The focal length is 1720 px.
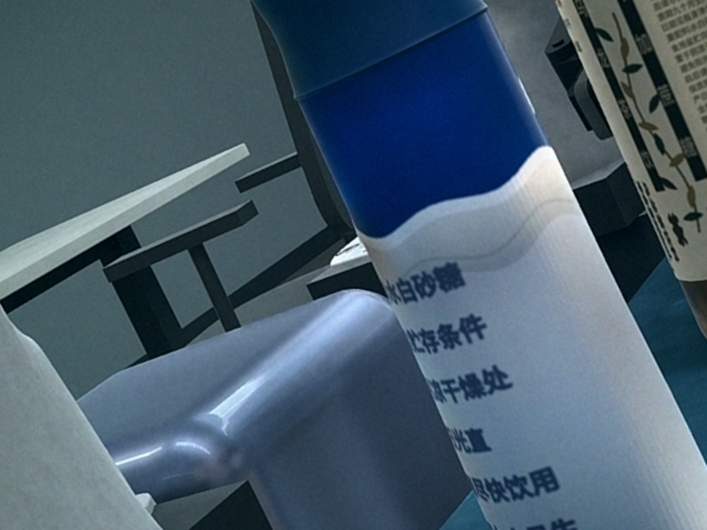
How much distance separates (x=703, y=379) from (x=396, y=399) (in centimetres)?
29.5

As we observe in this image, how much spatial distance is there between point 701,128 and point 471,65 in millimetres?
197

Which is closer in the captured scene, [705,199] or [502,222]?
[502,222]

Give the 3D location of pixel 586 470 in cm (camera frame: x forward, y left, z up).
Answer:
(36.5, -5.0, -4.4)

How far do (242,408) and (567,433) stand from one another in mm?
400

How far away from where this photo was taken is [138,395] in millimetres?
847

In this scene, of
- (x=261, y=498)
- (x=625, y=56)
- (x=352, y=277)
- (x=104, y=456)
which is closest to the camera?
(x=625, y=56)

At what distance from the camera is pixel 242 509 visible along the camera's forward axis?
59.3 cm

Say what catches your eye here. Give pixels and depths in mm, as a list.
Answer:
- blue white bottle (512,279): 360 mm

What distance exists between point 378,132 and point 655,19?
7.89 inches

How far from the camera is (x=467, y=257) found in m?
0.360

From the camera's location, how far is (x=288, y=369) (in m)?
0.787

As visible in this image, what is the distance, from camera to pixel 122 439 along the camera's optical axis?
2.485ft

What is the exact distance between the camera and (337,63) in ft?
1.171

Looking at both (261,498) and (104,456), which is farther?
(261,498)

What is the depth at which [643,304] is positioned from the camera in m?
0.688

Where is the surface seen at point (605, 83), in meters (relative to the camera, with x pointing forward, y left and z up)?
(0.552, -0.081, 0.058)

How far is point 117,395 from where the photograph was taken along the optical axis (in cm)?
87.7
